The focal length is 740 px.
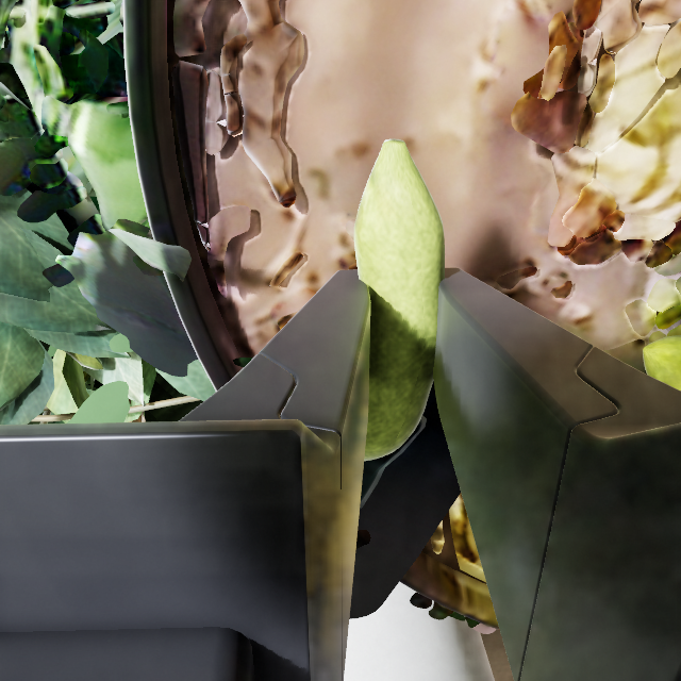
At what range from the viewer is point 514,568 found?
7.9 centimetres

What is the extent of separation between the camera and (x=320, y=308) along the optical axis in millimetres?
91

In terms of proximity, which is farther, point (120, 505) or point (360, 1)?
point (360, 1)

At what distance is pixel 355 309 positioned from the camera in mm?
91

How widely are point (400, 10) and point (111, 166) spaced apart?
0.083m

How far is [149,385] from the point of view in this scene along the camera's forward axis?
0.344 m

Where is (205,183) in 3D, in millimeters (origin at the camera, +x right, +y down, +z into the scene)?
(-23, -26, 124)

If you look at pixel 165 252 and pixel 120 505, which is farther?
pixel 165 252

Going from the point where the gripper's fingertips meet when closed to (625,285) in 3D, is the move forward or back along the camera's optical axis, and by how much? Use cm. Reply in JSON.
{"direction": "forward", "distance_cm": 2.5}

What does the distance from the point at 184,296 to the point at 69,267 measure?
0.083 m

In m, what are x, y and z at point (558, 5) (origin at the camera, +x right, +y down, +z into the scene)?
(0.033, -0.051, 0.113)

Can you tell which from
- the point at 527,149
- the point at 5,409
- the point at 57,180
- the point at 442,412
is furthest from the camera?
the point at 5,409

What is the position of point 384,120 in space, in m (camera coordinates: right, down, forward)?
(0.007, -0.036, 0.122)

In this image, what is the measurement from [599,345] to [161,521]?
122mm

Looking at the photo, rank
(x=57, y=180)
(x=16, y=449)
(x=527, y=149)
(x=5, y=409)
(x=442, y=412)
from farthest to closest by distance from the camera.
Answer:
1. (x=5, y=409)
2. (x=57, y=180)
3. (x=527, y=149)
4. (x=442, y=412)
5. (x=16, y=449)

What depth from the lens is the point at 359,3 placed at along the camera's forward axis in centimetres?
11.3

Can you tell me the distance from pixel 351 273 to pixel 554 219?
41 mm

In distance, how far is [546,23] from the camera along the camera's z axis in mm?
115

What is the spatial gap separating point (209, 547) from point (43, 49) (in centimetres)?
16.6

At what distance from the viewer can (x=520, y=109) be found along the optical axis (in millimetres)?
112

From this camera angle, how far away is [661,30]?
0.109 meters

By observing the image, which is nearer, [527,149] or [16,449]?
[16,449]

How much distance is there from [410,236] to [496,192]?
0.128ft

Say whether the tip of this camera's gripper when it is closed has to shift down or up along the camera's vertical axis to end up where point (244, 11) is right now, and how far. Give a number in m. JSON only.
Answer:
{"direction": "up", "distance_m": 0.045}

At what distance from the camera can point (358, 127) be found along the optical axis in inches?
4.81

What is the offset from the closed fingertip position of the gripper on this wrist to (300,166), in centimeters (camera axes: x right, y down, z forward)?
(-1.5, -2.4, 1.3)

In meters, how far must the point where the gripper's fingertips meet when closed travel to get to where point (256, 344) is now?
0.040
